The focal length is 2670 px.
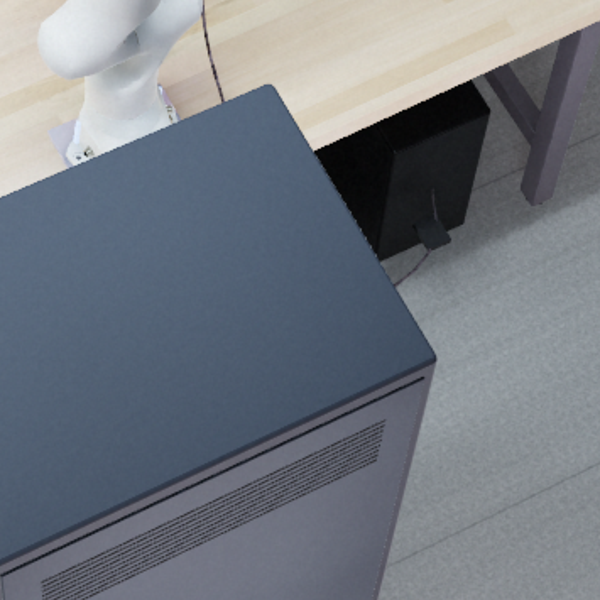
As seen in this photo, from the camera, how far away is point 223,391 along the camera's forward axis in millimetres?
3277

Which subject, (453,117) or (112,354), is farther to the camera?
(453,117)

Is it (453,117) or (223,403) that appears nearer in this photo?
(223,403)

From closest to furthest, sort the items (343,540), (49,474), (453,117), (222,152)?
(49,474), (222,152), (343,540), (453,117)

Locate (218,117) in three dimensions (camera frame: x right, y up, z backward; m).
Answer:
(-0.105, 0.236, -3.449)

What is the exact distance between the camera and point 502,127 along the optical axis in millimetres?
5201

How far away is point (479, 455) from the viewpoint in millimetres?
4889

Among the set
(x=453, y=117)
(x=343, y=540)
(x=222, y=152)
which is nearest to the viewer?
(x=222, y=152)

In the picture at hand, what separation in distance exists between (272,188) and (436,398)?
5.212 feet

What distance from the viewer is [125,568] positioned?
338.0 centimetres

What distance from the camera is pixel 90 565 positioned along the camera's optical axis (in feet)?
10.835

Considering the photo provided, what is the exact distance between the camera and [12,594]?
3.253 meters

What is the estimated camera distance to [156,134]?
3432 mm

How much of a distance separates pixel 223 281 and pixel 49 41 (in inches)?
26.92

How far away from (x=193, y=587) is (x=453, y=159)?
144.3cm

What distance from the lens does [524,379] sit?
4.962m

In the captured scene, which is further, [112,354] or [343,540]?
[343,540]

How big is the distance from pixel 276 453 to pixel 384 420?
0.555 feet

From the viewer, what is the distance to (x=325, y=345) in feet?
10.868

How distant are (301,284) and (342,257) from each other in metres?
0.065

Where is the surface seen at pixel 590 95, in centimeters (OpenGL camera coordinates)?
(57.3, 40.3, -524.5)

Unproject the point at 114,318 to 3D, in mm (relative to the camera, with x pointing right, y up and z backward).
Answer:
(-231, -23, -3312)

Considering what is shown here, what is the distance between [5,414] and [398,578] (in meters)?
1.656
